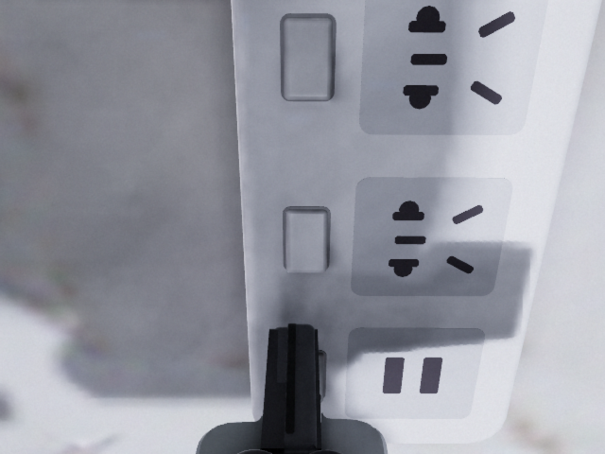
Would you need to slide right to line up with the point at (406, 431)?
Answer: yes
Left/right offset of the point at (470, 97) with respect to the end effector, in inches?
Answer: 1.4 inches to the right
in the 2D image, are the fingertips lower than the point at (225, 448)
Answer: no
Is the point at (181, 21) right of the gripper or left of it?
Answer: left
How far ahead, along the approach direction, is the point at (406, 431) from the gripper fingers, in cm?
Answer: 0.9 centimeters
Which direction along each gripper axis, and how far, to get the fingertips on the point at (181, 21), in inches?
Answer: 1.1 inches to the left, 2.8 inches up and 1.6 inches forward
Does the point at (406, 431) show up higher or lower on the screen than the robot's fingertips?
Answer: lower
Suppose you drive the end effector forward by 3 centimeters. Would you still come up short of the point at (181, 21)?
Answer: yes
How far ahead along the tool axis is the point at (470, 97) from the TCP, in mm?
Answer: 9 millimeters
